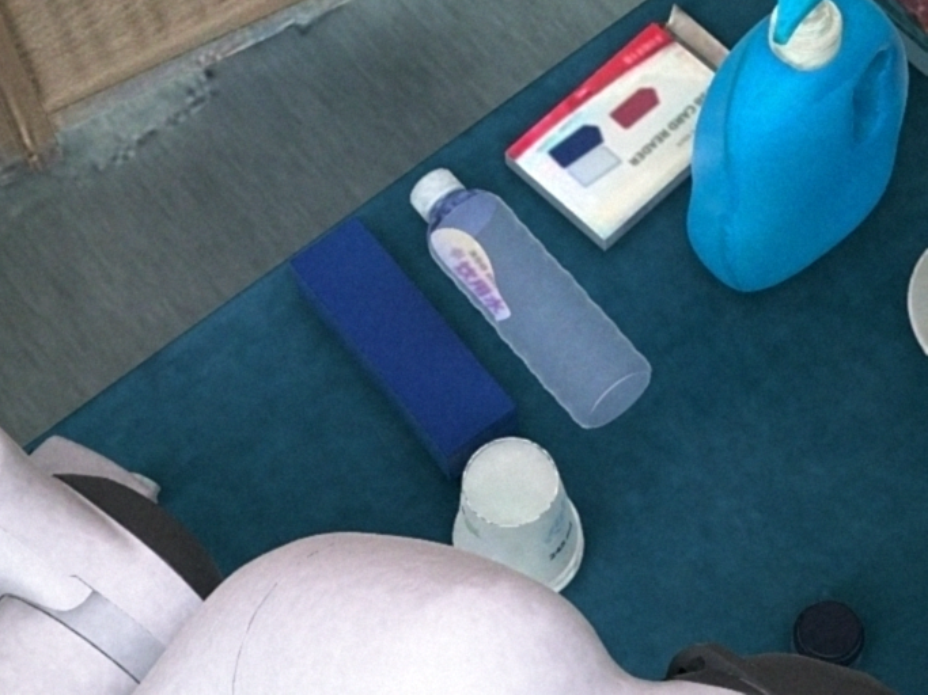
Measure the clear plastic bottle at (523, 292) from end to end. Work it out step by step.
True span ≈ 16.8 cm
Edges: (439, 200), (627, 407)
Apparent span = sqrt((627 - 439)^2 + (407 - 200)^2) = 280 px
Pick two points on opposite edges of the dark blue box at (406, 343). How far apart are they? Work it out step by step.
True span ≈ 5.9 cm
Edges: (367, 375), (441, 316)
Apparent span = sqrt((441 - 367)^2 + (375 - 316)^2) = 95 px
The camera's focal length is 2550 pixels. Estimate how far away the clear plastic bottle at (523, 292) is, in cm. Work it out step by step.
Distance from the camera = focal length * true span / apparent span = 2550 * 16.8 / 280 = 153.0 cm
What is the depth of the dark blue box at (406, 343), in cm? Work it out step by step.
Distance from the camera = focal length * true span / apparent span = 2550 * 5.9 / 95 = 158.4 cm
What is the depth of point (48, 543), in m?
1.087
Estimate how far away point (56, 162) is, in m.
2.504
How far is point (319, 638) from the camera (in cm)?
83.5
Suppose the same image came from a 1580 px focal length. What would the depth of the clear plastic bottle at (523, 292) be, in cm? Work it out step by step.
Distance from the camera = focal length * true span / apparent span = 1580 * 16.8 / 280 = 94.8 cm
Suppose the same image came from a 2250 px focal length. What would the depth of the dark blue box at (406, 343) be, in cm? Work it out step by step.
Distance from the camera = focal length * true span / apparent span = 2250 * 5.9 / 95 = 139.7 cm
